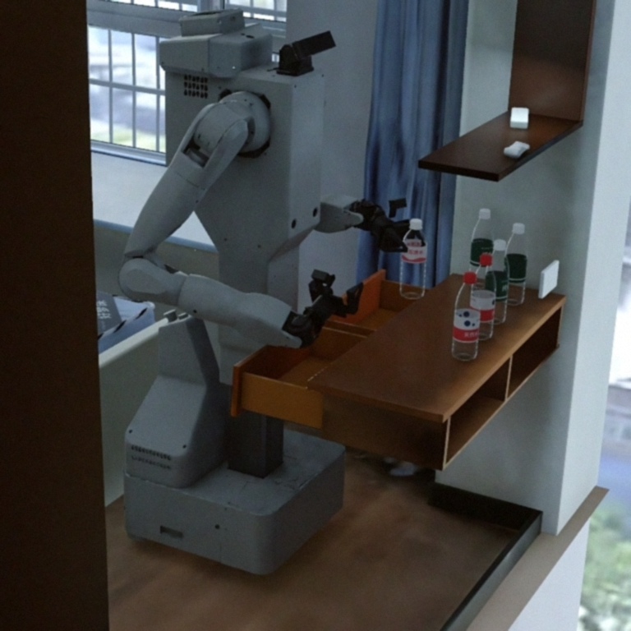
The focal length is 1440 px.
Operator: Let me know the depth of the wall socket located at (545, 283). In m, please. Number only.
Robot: 3.84
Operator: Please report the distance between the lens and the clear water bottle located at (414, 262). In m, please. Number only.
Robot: 3.82
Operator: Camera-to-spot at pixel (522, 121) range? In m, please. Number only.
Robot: 3.73
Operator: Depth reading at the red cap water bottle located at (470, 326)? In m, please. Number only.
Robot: 3.55
